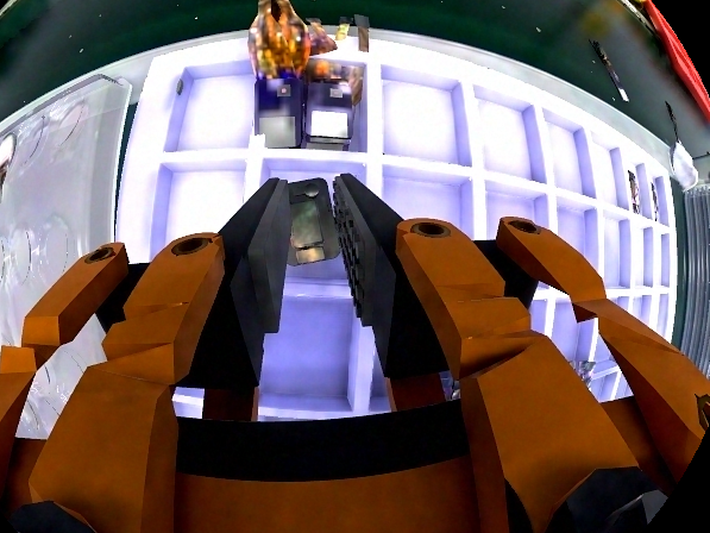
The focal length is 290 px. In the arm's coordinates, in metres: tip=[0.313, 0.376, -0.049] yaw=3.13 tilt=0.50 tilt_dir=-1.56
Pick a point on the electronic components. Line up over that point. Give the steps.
Electronic components: pixel (294, 41)
Where the gripper would land: (312, 213)
Offset right in the image ≈ -0.005 m
Offset up in the image ≈ 0.081 m
Image right, in the arm's axes = (cos(yaw), sin(yaw)) = (cos(3.13), sin(3.13)) = (-1.000, 0.012)
Image up, in the arm's axes = (-sin(yaw), cos(yaw)) = (-0.012, -1.000)
Move = offset right * image right + offset up * image up = -0.005 * (-1.000, 0.012) + 0.081 * (-0.012, -1.000) = (0.004, -0.081) m
Goal = tip + move = (0.313, 0.376) + (0.004, -0.081) = (0.317, 0.295) m
Distance to move = sqrt(0.004^2 + (-0.081)^2) = 0.081 m
Lined up before the move (within 0.02 m)? 0.081 >= 0.02, so no
